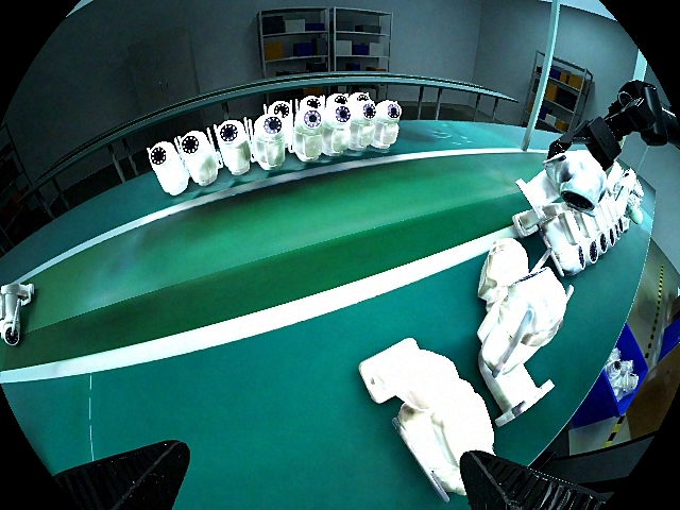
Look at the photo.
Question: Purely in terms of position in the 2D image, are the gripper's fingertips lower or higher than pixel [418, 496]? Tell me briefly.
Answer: The gripper's fingertips are higher in the 2D image.

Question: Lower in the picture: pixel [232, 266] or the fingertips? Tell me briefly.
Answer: The fingertips are lower in the picture.

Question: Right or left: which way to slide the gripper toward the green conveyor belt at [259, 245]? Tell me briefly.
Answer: From what I can see, left.

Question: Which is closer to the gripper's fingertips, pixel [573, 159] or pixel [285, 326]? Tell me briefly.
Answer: closer: pixel [285, 326]

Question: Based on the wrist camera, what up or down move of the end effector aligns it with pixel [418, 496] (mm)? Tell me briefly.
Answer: It's 250 mm down.

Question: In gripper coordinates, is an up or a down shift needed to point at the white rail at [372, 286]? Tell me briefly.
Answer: It's down.

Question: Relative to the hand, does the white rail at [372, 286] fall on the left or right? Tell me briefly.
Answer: Looks like right.

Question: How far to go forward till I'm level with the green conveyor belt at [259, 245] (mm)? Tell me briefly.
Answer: Still 420 mm.

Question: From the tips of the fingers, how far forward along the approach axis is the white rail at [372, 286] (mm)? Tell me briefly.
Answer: Around 339 mm forward.

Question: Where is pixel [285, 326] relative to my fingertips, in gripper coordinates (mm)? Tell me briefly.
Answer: It's 77 mm left, 101 mm down and 276 mm forward.

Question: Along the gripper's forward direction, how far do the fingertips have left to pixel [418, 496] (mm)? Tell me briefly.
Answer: Approximately 71 mm.

